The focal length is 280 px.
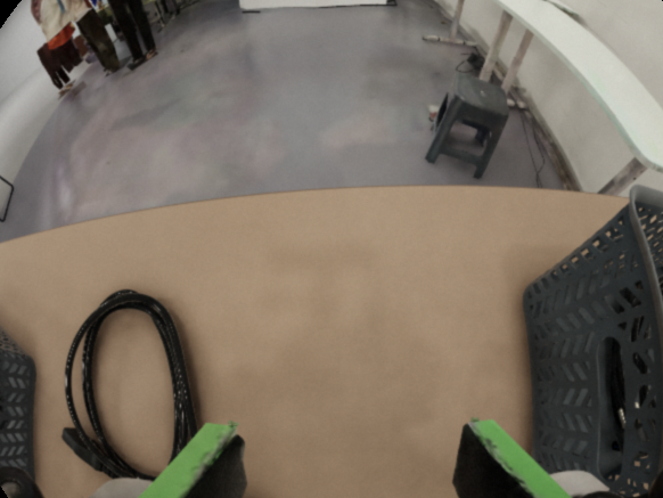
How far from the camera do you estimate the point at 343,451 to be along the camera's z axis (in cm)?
15.4

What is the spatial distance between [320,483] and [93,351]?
0.22 meters

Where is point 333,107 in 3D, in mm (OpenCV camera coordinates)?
(5, -858, 1577)

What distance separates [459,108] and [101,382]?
1.37 m

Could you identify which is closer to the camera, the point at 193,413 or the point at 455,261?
the point at 193,413

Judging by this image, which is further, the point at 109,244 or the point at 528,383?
the point at 109,244

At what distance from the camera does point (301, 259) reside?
212mm

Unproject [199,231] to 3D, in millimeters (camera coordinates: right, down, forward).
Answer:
(-113, -15, 225)

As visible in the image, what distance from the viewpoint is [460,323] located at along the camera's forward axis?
187 millimetres

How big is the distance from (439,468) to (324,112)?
5.643 ft

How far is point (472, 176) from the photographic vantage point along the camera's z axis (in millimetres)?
1347

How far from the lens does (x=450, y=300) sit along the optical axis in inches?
7.66

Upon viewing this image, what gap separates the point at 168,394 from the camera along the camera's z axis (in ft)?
0.56

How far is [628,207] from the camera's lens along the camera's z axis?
0.08 m

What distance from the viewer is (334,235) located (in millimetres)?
219

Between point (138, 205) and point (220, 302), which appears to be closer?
point (220, 302)

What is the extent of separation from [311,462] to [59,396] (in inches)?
10.16
